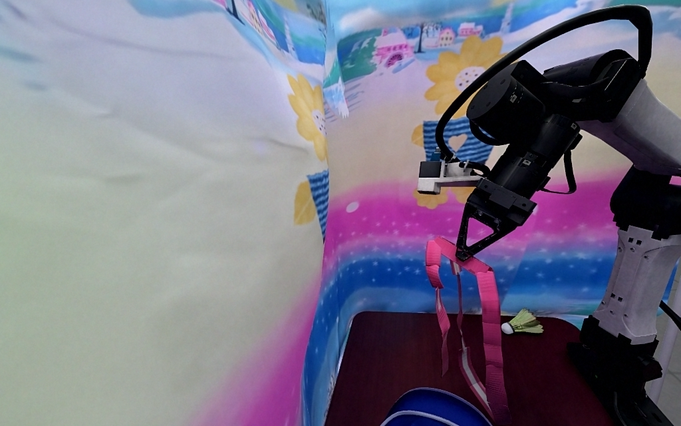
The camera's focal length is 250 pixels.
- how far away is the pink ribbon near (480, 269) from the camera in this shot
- It's about 0.327m away.
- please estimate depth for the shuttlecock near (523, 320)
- About 0.637m from the camera.
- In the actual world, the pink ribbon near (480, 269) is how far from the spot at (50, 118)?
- Straight line: 0.400m.
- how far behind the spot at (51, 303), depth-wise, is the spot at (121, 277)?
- Roughly 0.025m.
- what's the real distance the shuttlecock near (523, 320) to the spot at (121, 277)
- Just about 0.815m.
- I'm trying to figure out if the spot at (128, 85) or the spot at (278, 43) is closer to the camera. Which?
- It looks like the spot at (128, 85) is nearer.
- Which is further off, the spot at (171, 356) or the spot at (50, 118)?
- That would be the spot at (171, 356).
